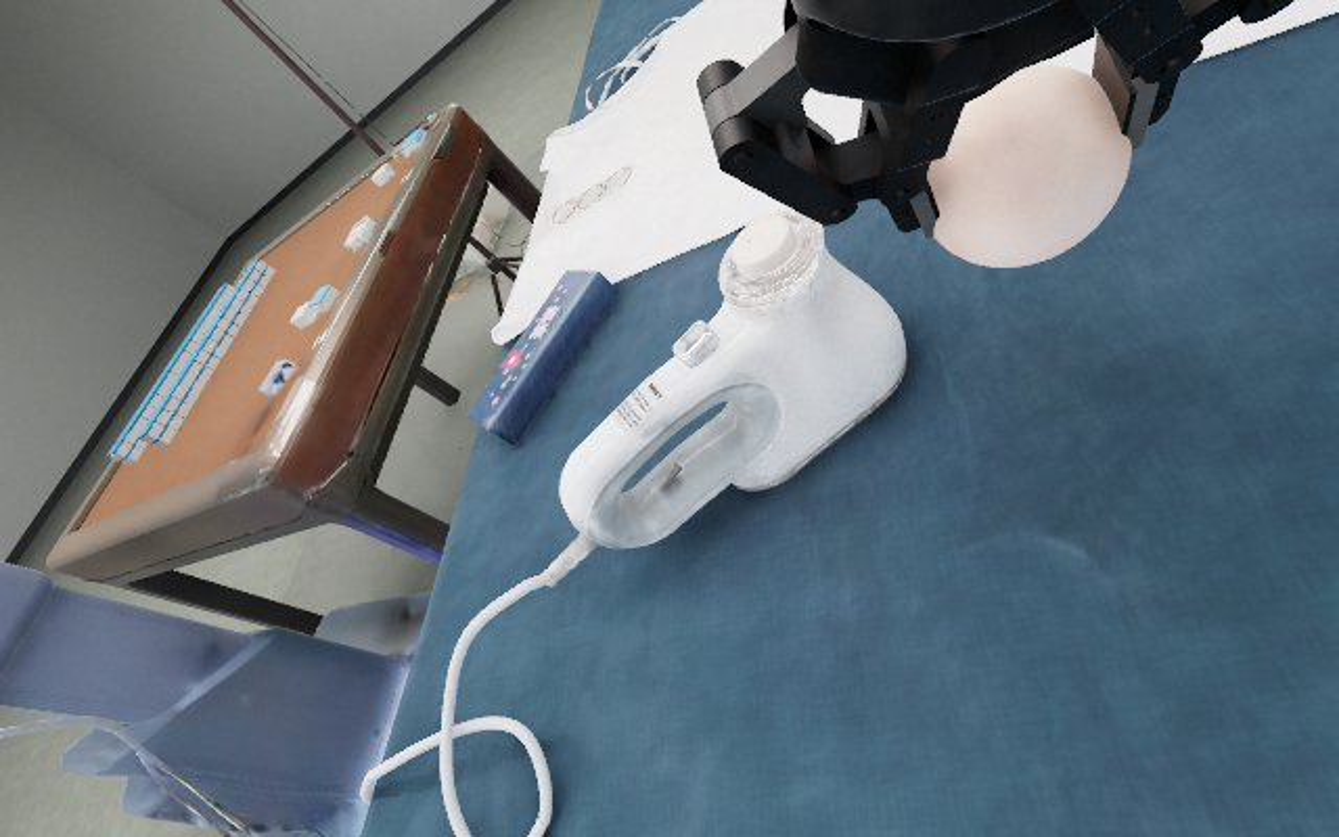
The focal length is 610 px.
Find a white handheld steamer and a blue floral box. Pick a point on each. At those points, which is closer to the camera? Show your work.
White handheld steamer: pixel (802, 350), depth ~ 29.1 cm
Blue floral box: pixel (540, 348), depth ~ 49.7 cm
Depths: 29.1 < 49.7
Answer: white handheld steamer
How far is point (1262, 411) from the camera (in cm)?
23.0
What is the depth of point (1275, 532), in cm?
21.1
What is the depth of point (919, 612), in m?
0.26
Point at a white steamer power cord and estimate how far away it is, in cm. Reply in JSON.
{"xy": [469, 635], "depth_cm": 31.5}
